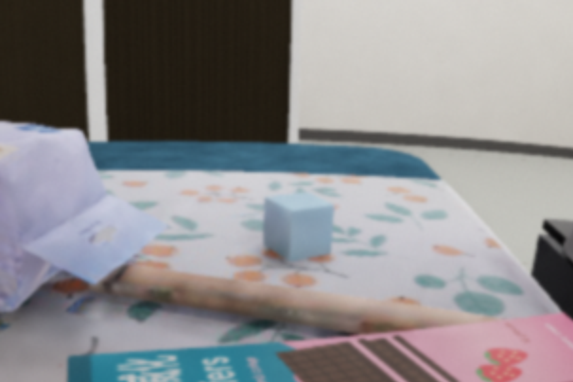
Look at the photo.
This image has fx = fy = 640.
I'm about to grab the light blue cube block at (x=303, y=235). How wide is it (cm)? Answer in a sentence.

To fit around the light blue cube block at (x=303, y=235), the fingers should spread 5cm.

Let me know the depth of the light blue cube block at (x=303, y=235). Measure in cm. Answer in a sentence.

The estimated depth of the light blue cube block at (x=303, y=235) from the camera is 42cm.

